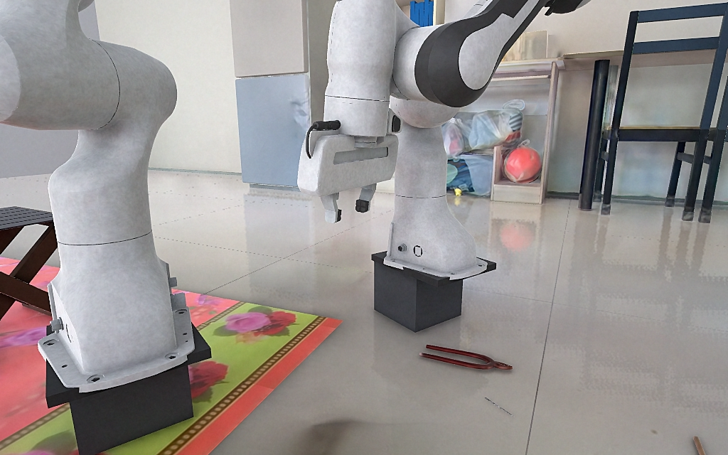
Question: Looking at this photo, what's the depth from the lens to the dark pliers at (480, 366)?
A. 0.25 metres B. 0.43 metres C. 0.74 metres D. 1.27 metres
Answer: C

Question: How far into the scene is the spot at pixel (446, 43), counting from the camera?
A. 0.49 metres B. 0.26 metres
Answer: A

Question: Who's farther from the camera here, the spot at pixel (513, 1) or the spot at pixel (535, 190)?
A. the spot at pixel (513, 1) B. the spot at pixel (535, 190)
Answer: B

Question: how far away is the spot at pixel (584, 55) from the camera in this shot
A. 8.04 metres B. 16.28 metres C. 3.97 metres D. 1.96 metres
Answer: D

